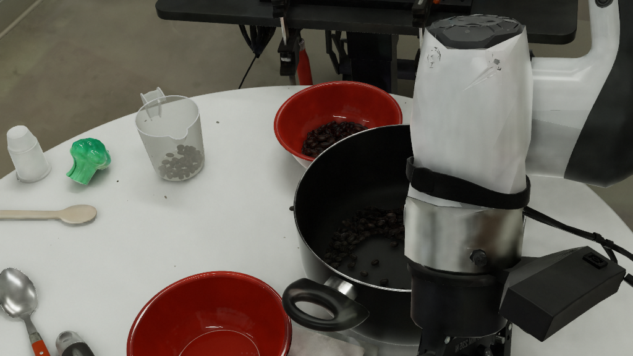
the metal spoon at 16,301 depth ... 37.6 inches
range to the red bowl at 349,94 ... 44.0 inches
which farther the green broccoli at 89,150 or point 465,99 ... The green broccoli at 89,150
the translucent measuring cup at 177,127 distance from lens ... 43.6 inches
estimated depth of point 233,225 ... 40.1 inches
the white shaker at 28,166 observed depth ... 43.0 inches
